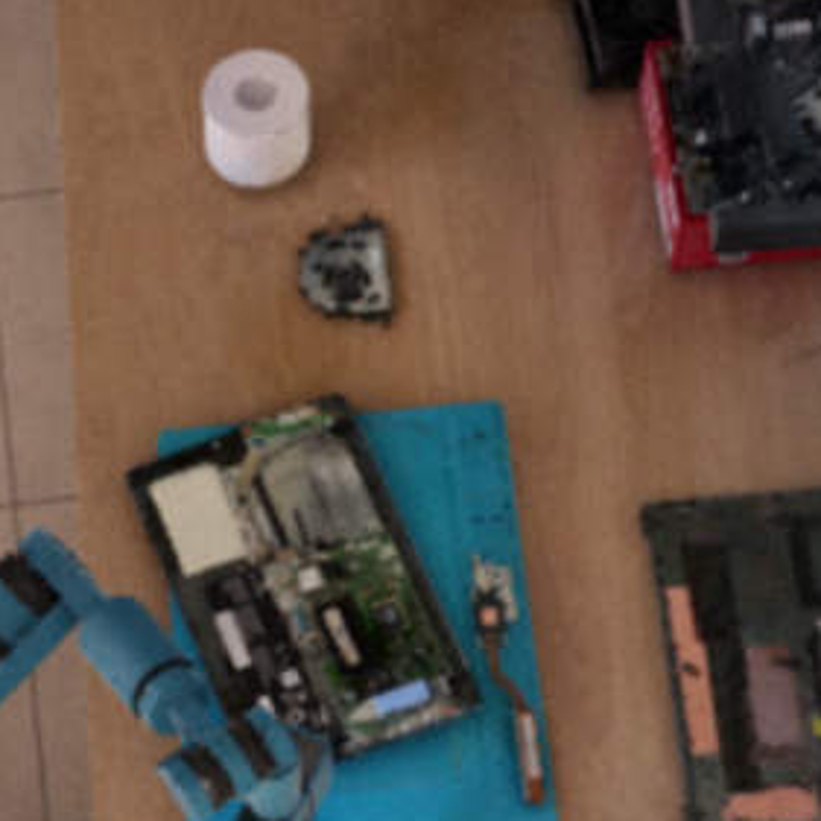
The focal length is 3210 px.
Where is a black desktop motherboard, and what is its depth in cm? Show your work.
Pixel: (784, 127)
Edge pixels: (786, 23), (810, 201)
Span in the image = √((810 - 786)² + (201 - 23)²) = 180 px
True span ≈ 18.5 cm
Distance from the camera = focal length × true span / span in the image = 3210 × 18.5 / 180 = 329.9 cm
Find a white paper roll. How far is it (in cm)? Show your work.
Pixel: (276, 150)
Edge pixels: (257, 50), (257, 186)
Span in the image = 186 - 50 = 136 px
True span ≈ 13.9 cm
Distance from the camera = focal length × true span / span in the image = 3210 × 13.9 / 136 = 328.1 cm
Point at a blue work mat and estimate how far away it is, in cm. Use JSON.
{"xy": [428, 480], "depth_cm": 318.1}
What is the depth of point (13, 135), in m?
4.251
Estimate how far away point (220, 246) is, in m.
3.308
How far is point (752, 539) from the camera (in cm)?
313.3
